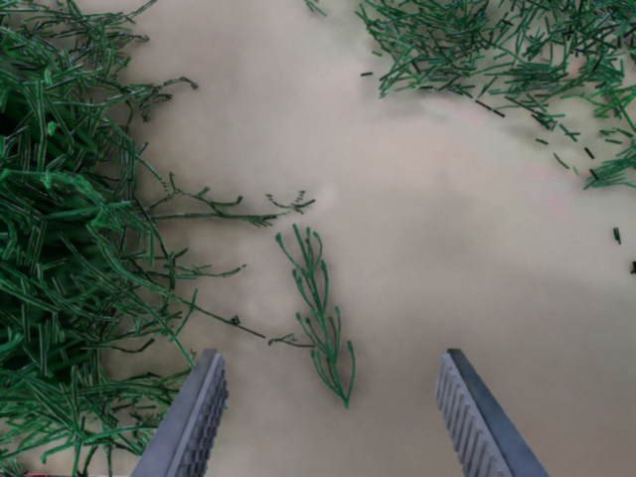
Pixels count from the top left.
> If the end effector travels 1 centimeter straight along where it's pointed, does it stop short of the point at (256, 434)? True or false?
True
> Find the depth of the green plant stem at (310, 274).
Around 21.1 centimeters
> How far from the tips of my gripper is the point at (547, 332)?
Around 16.8 centimeters
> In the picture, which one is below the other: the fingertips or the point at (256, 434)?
The point at (256, 434)
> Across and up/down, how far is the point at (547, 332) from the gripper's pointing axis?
14.5 centimeters right, 4.4 centimeters down
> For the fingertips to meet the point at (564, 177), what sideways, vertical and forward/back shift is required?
17.1 centimeters right, 4.7 centimeters up, 12.8 centimeters forward
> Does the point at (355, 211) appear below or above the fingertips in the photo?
Above
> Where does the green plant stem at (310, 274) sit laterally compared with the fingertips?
1.0 centimeters left
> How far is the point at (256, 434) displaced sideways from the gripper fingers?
4.2 centimeters left
